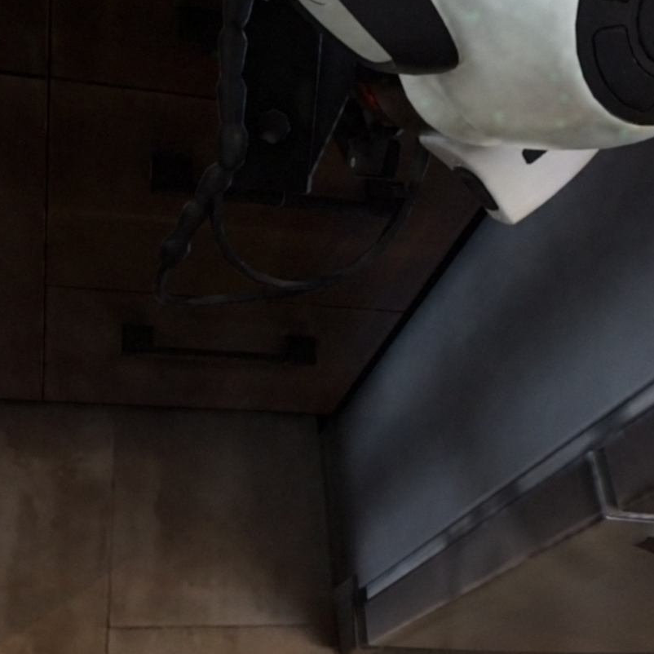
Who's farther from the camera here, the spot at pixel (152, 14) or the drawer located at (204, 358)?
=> the drawer located at (204, 358)
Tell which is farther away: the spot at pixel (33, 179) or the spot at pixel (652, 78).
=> the spot at pixel (33, 179)
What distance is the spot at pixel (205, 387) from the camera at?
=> 110.9cm
